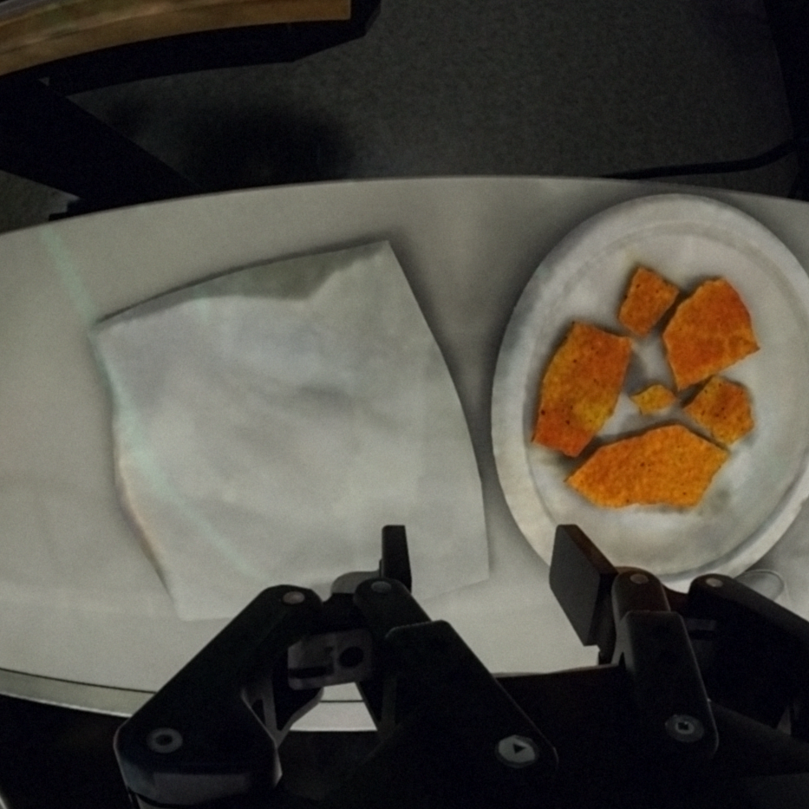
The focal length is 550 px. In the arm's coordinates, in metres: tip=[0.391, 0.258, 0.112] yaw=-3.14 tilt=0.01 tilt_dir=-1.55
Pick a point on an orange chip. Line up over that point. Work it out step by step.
Orange chip: at (709, 340)
Where the gripper would land: (463, 516)
Offset right in the picture ≈ 0.092 m
Offset up in the picture ≈ 0.068 m
Picture right, in the arm's axes = (cos(yaw), sin(yaw)) = (cos(-3.14), sin(-3.14)) = (-1.000, -0.002)
Picture up, in the arm's axes = (-sin(yaw), cos(yaw)) = (0.002, -1.000)
Move = offset right · picture right + offset up · picture up = 0.092 · (-1.000, -0.002) + 0.068 · (0.002, -1.000) = (-0.092, -0.068) m
Goal = tip + move = (0.391, 0.258) + (-0.092, -0.068) = (0.299, 0.190) m
Length of the move = √((-0.092)² + (-0.068)²) = 0.114 m
Lined up before moving (within 0.02 m)? 0.114 ≥ 0.02, so no
